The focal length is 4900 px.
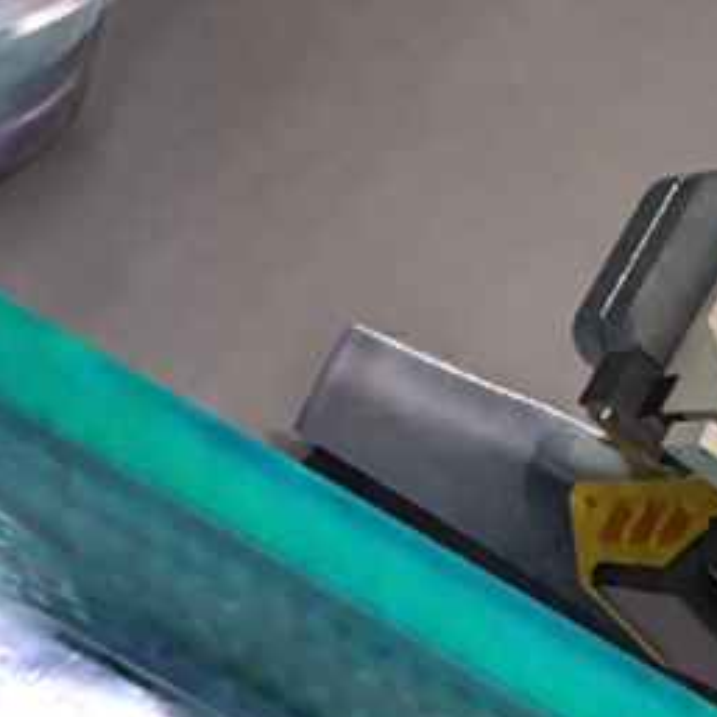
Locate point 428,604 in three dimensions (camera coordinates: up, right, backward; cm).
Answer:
(-4.5, 1.3, -89.3)

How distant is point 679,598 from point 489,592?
75 mm

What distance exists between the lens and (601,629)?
1.064 metres

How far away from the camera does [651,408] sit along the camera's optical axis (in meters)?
0.900

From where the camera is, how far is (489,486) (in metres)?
1.041

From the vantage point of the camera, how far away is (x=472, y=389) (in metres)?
1.043

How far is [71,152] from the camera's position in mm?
1129

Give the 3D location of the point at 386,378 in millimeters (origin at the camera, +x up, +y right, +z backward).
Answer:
(-4, 6, -1050)

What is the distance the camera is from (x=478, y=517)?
3.427 feet

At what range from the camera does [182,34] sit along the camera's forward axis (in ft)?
3.775

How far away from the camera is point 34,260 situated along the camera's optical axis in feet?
3.645

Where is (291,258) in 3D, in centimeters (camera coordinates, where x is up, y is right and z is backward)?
(2.3, -1.5, -111.8)

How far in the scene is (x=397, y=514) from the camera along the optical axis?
3.526 feet
